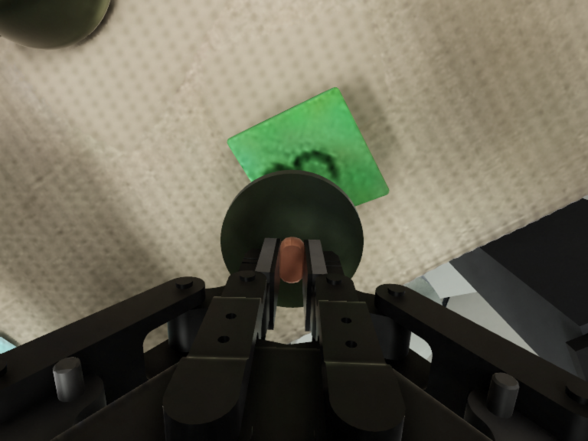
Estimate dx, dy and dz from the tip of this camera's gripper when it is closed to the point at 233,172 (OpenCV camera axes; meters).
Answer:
(-0.044, -0.055, 0.119)

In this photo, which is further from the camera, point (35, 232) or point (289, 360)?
point (35, 232)

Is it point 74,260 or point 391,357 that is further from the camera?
point 74,260

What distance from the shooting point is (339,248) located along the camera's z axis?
16.6cm

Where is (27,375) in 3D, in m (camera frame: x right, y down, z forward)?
(-0.052, 0.030, 0.073)

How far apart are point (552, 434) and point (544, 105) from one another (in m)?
0.26

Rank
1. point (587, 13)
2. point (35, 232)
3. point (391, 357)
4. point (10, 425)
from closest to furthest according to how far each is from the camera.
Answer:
1. point (10, 425)
2. point (391, 357)
3. point (587, 13)
4. point (35, 232)

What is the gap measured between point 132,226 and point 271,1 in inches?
7.45

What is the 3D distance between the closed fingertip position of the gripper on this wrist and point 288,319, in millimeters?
169

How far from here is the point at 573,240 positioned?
41.3cm

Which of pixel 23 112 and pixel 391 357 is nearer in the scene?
pixel 391 357

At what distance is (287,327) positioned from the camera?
31.3 cm

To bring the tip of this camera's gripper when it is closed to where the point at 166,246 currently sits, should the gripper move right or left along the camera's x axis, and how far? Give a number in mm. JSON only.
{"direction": "left", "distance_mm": 99}

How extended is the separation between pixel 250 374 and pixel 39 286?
0.996ft

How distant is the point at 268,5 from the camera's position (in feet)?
0.79

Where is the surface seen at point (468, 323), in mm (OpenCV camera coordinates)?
(45, 27, 96)

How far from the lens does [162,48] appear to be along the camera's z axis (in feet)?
0.82

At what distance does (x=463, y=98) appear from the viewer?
25.7cm

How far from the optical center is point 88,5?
0.729 ft

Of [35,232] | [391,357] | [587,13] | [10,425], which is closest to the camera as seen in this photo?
[10,425]

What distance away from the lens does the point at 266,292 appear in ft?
0.39

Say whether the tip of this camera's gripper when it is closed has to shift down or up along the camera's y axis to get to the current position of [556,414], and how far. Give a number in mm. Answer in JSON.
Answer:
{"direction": "down", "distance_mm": 18}

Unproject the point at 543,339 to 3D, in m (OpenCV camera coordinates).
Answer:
(0.283, 0.135, 0.422)

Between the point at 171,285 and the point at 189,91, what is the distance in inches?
7.36

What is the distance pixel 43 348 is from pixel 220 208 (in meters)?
0.20

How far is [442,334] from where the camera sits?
0.297ft

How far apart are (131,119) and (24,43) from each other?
7.2cm
